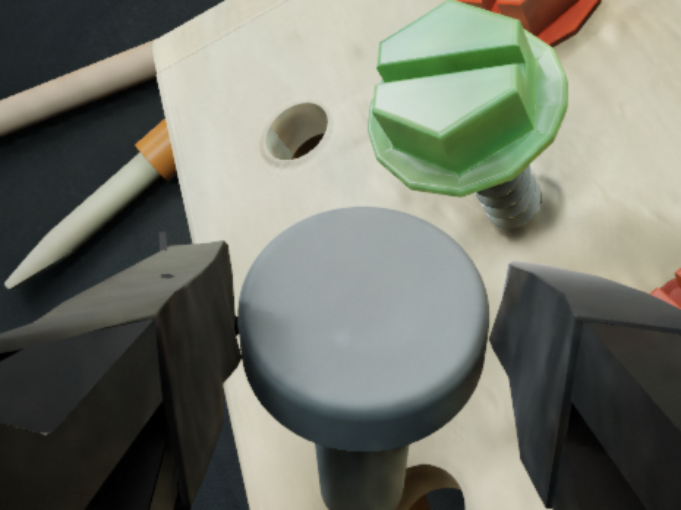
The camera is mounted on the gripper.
The distance from the camera to the green screw near [511, 98] comes out to six inches.
Out of the grey peg near [344, 326] and the screwdriver near [161, 161], the one further from the camera is the screwdriver.
Of the spot at pixel [73, 68] and the spot at pixel [447, 135], nearest the camera position is the spot at pixel [447, 135].
Comparing how far the spot at pixel [631, 78] and the spot at pixel [574, 479] are from the camera, the nearer is the spot at pixel [574, 479].
Between the screwdriver near [161, 161] and the spot at pixel [574, 479], the distance is thirteen inches.
